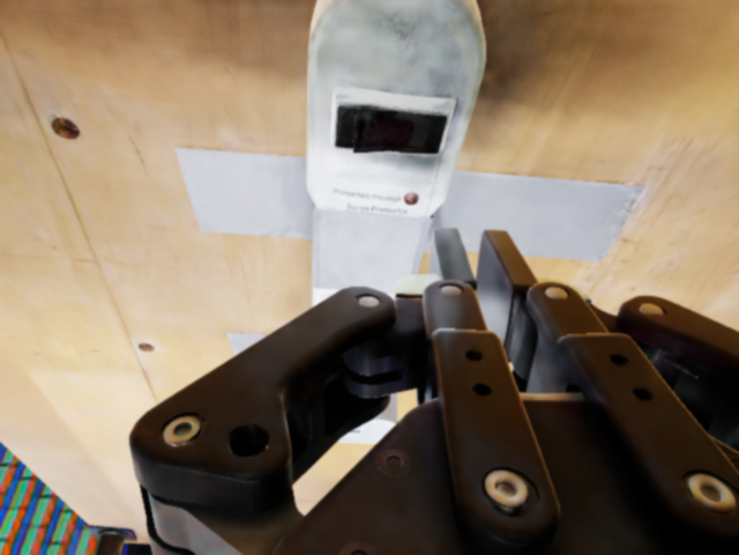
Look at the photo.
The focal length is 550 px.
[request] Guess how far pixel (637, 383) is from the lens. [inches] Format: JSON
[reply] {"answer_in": 3.4}
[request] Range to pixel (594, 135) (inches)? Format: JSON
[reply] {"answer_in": 8.1}
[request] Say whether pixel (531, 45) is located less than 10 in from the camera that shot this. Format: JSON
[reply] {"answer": true}
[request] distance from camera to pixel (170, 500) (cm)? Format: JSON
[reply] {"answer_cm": 7.9}
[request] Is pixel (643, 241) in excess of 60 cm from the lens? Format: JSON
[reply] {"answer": false}
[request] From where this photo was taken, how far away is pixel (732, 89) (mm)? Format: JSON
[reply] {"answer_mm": 189}
